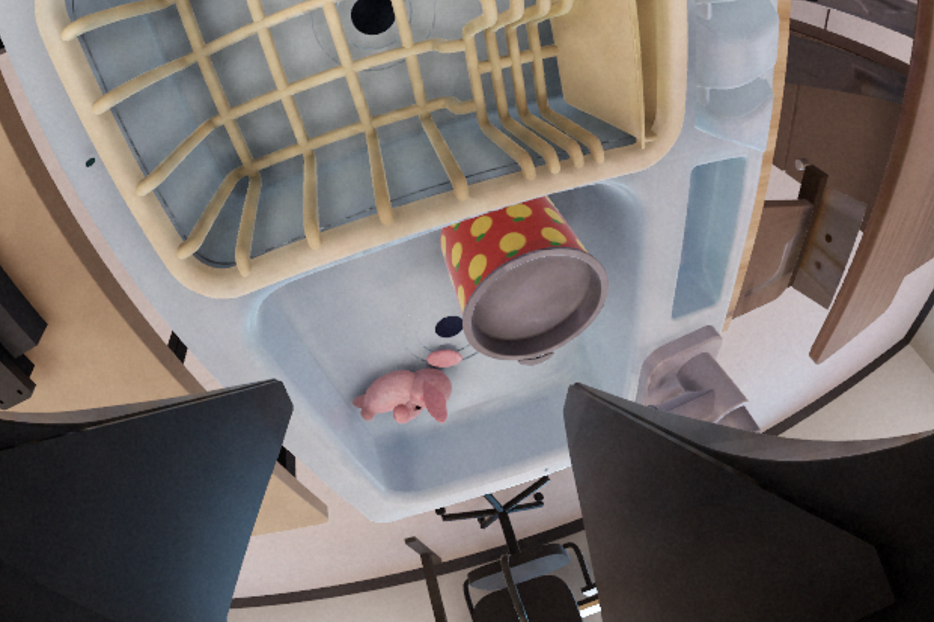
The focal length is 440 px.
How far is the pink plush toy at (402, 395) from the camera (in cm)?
28.2
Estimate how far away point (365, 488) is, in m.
0.262
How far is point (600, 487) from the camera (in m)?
0.077
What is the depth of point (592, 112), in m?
0.150
